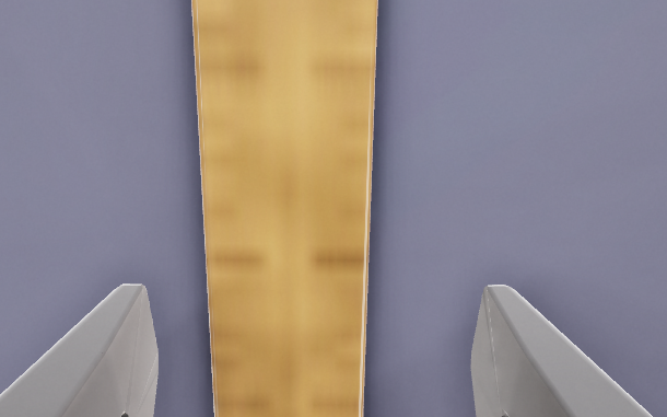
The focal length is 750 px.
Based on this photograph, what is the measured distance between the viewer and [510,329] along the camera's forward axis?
0.08 m

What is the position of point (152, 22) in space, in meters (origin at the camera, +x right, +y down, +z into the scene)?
(-0.024, -0.024, 0.098)

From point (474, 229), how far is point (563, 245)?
0.01 m

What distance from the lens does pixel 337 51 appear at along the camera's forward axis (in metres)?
0.10

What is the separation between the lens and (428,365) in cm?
11.9

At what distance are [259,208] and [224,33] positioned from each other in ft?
0.08

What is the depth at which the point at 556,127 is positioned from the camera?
0.10 meters

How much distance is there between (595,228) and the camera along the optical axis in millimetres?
110

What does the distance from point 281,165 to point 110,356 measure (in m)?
0.04

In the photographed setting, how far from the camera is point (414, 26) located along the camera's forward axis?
0.324 ft

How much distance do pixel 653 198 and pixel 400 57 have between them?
0.138 feet

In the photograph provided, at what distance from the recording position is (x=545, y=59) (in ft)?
0.33

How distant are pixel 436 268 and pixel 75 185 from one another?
0.176ft

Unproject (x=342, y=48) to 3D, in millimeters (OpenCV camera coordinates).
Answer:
(1, -20, 94)

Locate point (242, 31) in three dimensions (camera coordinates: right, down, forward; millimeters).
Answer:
(-11, -22, 93)

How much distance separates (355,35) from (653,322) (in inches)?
2.54

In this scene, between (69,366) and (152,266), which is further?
(152,266)

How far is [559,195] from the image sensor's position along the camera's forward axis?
0.355ft

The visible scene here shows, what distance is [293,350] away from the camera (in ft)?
0.36

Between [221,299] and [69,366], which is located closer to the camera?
[69,366]
